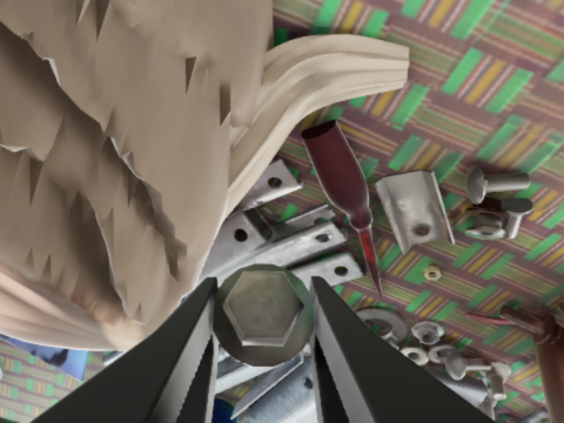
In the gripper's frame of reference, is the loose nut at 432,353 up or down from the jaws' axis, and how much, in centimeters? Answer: 23.1 centimeters down
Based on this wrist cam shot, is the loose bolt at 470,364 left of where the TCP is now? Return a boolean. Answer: false
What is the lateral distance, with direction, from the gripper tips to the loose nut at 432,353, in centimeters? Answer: 15.2 centimeters right
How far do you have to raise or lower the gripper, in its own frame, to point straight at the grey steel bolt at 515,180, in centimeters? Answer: 4.3 centimeters down
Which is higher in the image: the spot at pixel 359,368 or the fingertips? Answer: the fingertips
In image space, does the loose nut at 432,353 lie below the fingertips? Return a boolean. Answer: true
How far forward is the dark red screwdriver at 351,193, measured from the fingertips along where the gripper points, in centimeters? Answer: around 16.4 centimeters
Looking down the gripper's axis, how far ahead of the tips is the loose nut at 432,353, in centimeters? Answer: around 18.3 centimeters
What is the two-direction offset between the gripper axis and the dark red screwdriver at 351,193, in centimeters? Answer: 5.8 centimeters right, 5.8 centimeters down
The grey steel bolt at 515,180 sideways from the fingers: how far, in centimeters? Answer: 15.5 centimeters right
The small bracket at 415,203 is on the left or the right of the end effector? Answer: right
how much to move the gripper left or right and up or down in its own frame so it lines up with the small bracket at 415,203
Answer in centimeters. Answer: 10.6 centimeters right, 7.4 centimeters down
